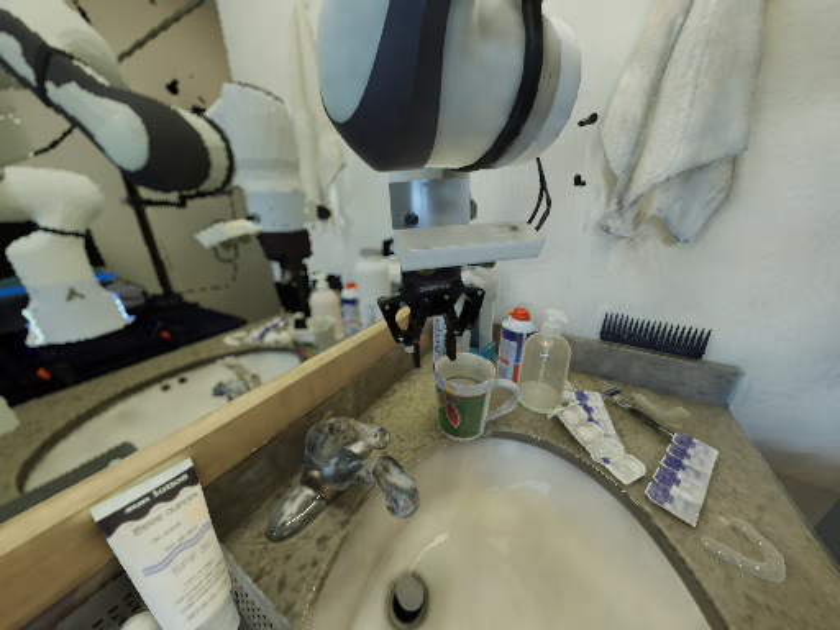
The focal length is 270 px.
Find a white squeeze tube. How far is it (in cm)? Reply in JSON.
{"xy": [189, 552], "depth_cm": 21.1}
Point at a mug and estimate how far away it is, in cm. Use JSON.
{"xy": [468, 419], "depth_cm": 38.8}
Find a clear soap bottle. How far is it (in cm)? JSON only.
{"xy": [547, 376], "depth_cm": 43.2}
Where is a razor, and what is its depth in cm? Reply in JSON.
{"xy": [640, 415], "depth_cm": 44.0}
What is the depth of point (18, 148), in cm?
15.5
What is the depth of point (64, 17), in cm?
16.0
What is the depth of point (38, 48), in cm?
15.5
